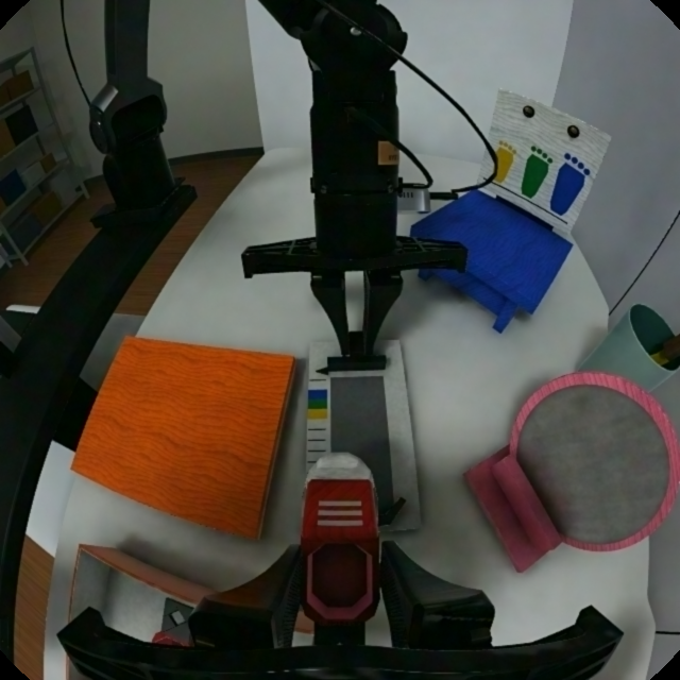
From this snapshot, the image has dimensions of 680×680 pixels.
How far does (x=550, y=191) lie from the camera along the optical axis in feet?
0.889

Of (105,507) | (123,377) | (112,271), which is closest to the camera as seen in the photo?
(105,507)

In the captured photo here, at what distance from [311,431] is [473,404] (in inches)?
5.66

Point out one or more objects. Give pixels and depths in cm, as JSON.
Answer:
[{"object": "flat orange slab", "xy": [173, 435], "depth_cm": 22.9}, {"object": "white footprint panel", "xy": [538, 153], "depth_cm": 25.4}, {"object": "pink stand", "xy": [505, 475], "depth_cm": 20.1}, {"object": "shoe", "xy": [352, 596], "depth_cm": 12.3}, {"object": "mirror", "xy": [632, 449], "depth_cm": 12.0}]

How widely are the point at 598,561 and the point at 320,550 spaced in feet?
0.836

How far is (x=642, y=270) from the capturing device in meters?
0.259

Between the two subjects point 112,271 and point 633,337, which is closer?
point 633,337

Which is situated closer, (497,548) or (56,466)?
(497,548)

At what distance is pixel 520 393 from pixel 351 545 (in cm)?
21.6

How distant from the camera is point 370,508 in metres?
0.133

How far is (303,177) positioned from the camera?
1.679 ft

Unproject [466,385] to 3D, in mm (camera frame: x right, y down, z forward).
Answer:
(117, 42, 274)

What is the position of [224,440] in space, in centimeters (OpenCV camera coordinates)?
(-9.0, 7.8, 22.8)

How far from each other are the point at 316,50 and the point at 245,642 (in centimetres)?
24.7

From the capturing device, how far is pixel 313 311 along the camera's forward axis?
12.90 inches

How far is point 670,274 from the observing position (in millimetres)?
208

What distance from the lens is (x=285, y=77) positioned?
48.3cm

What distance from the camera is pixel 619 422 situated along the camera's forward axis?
0.128 meters
